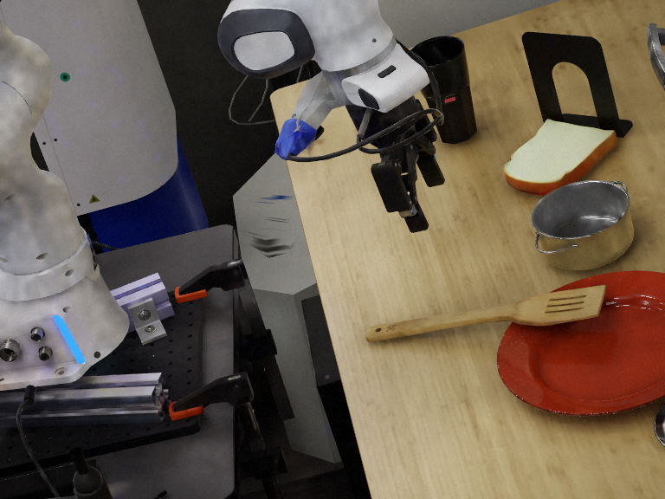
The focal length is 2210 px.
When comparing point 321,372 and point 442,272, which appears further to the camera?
point 321,372

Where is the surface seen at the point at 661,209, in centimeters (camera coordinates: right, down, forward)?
(40.3, -4.9, 270.7)

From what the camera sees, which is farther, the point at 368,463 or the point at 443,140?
the point at 443,140

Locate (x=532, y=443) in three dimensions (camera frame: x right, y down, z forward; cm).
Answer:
(21.9, 21.1, 240.8)

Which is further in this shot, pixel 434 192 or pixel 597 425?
pixel 434 192

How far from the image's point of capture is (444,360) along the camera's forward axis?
2572 mm

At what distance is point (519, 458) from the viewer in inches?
94.17

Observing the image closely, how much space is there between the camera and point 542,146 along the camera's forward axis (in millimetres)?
2854

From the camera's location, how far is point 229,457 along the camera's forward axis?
262.3 cm

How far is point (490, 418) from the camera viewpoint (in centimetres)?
246.2

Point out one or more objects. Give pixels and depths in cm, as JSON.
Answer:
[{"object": "small silver pot", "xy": [571, 220], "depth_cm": 272.6}, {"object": "wooden spatula", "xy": [539, 314], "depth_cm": 253.4}, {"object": "black bookend", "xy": [567, 48], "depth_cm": 281.6}]

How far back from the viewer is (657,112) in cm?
289.1

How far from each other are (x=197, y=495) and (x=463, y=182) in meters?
0.582

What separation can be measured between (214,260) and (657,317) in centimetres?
71.2

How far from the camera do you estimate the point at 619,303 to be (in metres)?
2.558

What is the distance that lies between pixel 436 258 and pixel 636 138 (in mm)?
323

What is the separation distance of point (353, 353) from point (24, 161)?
45.0 cm

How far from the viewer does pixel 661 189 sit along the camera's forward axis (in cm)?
274.2
